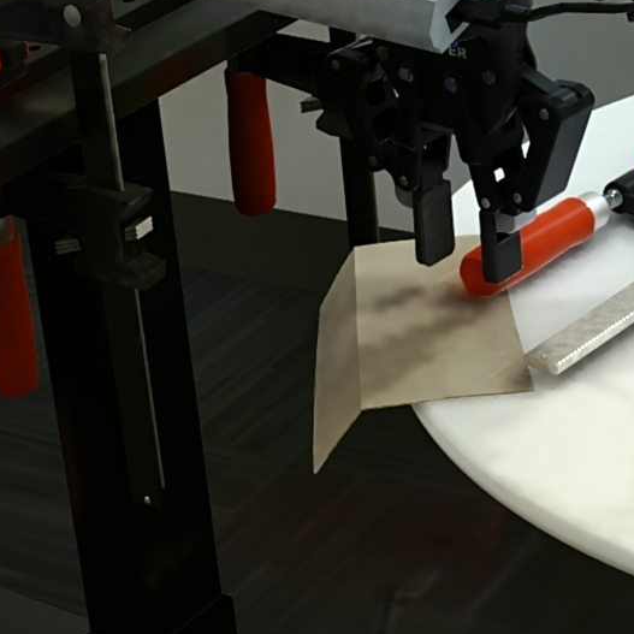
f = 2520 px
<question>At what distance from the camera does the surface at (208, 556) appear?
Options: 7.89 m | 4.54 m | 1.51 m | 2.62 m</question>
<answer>1.51 m</answer>
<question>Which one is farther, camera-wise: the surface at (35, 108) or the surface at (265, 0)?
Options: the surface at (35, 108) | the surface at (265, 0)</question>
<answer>the surface at (35, 108)</answer>
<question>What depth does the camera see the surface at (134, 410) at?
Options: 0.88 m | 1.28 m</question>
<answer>1.28 m</answer>
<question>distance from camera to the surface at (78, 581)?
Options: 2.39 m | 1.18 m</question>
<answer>2.39 m</answer>
